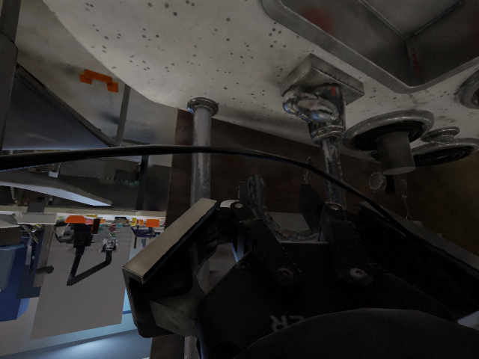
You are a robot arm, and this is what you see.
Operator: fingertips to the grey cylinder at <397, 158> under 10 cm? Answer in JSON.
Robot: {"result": false}
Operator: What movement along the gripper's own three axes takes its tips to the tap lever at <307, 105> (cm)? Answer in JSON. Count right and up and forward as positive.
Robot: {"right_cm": 3.5, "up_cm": 6.2, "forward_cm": 5.1}
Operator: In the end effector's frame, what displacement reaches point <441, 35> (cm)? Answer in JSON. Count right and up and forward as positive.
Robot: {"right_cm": 20.8, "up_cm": 13.4, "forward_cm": 13.6}
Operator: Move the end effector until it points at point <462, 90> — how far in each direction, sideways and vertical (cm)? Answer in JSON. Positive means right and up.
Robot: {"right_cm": 25.2, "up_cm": 7.5}
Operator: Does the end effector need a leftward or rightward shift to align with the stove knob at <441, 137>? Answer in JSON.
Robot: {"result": "right"}
